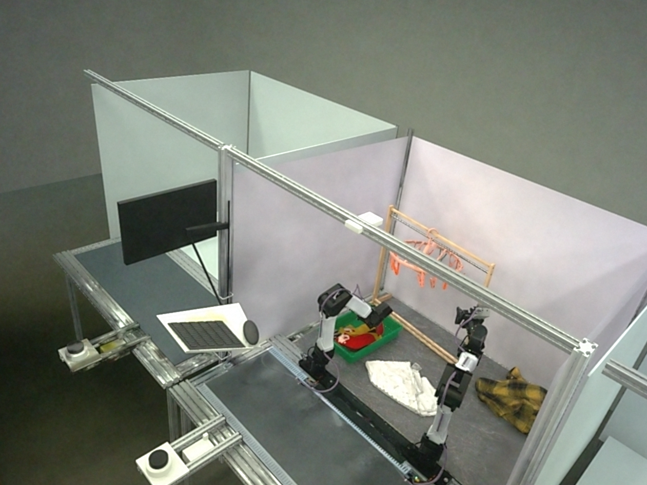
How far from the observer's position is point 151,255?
5.932 ft

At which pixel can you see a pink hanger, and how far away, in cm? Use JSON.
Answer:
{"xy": [425, 251], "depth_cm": 229.0}

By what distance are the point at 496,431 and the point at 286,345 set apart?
1.00 metres

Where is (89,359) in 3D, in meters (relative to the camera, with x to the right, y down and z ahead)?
(-0.996, 0.499, 2.163)

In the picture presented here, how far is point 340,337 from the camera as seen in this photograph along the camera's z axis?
246.9 cm

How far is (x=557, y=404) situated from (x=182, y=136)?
2629 millimetres

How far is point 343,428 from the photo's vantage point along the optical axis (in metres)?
2.04

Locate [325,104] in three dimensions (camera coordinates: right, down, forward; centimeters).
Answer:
(0.9, -77.3, 285.2)

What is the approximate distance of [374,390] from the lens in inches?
88.08

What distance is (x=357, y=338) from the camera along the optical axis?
2472 mm

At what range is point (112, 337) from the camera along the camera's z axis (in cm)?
232.3

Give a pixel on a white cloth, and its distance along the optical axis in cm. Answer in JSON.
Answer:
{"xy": [405, 393], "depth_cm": 220.0}

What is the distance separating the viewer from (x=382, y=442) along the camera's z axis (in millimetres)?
2005

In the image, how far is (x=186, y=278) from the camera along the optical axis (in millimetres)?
2804

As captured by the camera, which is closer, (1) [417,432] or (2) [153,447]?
(1) [417,432]

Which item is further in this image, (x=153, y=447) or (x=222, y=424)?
(x=153, y=447)

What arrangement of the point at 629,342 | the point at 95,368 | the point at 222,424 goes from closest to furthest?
the point at 629,342 < the point at 222,424 < the point at 95,368

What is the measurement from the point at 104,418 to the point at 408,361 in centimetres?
175.5

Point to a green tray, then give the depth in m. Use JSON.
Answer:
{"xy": [350, 358], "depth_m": 2.342}

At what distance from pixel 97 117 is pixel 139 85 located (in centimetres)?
28.8

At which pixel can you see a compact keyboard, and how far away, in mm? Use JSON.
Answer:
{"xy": [220, 331], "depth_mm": 1912}

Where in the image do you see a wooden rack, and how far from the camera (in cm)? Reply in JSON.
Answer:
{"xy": [488, 280], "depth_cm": 212.6}
